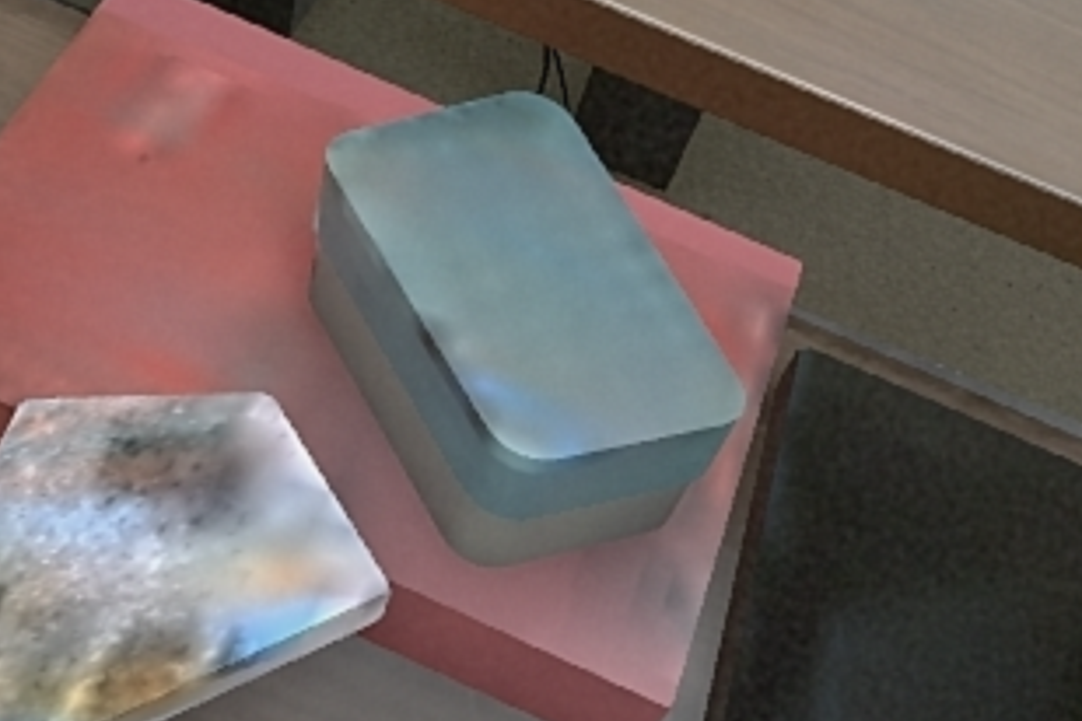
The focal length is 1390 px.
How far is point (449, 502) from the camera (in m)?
0.342
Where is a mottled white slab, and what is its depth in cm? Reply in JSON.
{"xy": [103, 582], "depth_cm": 30.5}
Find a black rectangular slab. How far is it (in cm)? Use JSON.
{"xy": [999, 638], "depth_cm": 39.8}
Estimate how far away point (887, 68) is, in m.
0.471
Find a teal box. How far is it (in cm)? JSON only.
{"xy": [470, 264], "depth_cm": 34.1}
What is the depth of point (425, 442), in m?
0.345
